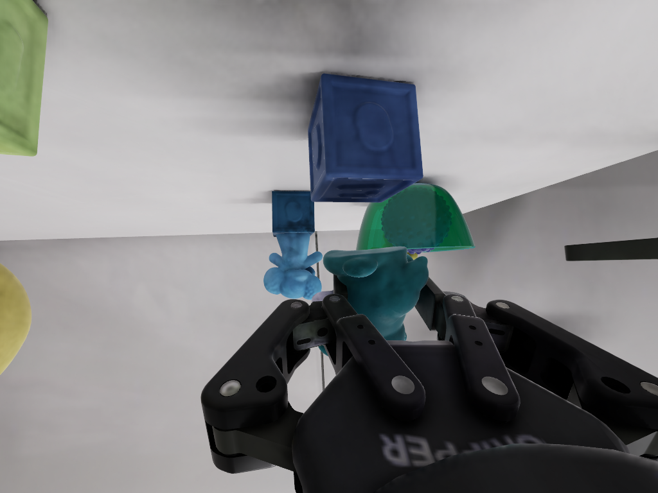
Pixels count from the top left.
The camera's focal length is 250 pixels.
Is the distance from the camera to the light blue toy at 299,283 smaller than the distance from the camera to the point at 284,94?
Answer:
No.
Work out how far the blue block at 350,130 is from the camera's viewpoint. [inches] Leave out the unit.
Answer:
5.0
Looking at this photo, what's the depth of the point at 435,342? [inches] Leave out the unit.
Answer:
3.7
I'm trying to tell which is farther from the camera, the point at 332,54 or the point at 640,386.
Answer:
point at 332,54
